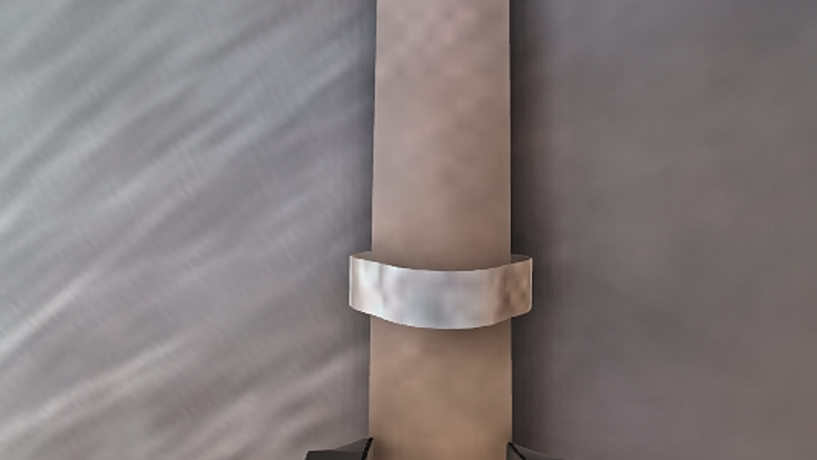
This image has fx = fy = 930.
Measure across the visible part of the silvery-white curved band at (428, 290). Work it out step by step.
Actual span: about 4.4 cm
Opposite edges: (349, 289), (531, 292)
Span in pixels = sqrt((531 - 349)^2 + (292 - 289)^2) = 182 px
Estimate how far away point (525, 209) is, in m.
0.239
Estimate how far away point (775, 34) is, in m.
0.231
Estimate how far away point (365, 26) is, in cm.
23.7
